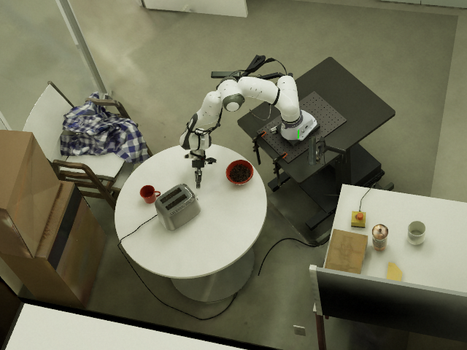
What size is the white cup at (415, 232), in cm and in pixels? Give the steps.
True size ≈ 13.9 cm
Edge pixels: (414, 244), (418, 220)
Size in pixels = sqrt((418 - 414)^2 + (244 - 220)^2) = 24 px
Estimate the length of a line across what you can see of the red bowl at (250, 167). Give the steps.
True size ≈ 16.2 cm
Edge pixels: (226, 171), (253, 171)
Size in pixels = 253 - 226 = 27 px
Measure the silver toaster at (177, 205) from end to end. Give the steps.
True size ≈ 26.5 cm
Edge pixels: (159, 219), (196, 193)
Size in pixels = sqrt((196 - 159)^2 + (219 - 193)^2) = 45 px
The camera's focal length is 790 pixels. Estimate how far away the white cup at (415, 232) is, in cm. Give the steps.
Distance from the camera = focal length * true size / size in pixels = 790 * 13.9 / 24 = 457.5 cm
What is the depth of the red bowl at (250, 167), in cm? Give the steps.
Distance from the camera = focal length * true size / size in pixels = 790 * 16.2 / 27 = 474.0 cm
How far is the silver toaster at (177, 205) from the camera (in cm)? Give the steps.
Distance from the camera = focal length * true size / size in pixels = 790 * 26.5 / 45 = 465.2 cm
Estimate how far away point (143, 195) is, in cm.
474.7
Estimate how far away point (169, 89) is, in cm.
616.8
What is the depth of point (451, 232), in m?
4.38
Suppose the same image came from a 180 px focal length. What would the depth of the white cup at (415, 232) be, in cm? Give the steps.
Distance from the camera = focal length * true size / size in pixels = 180 * 13.9 / 24 = 104.2 cm
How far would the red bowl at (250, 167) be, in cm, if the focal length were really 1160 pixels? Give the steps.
Distance from the camera = focal length * true size / size in pixels = 1160 * 16.2 / 27 = 696.0 cm
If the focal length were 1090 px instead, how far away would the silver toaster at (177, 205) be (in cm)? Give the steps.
Distance from the camera = focal length * true size / size in pixels = 1090 * 26.5 / 45 = 641.9 cm
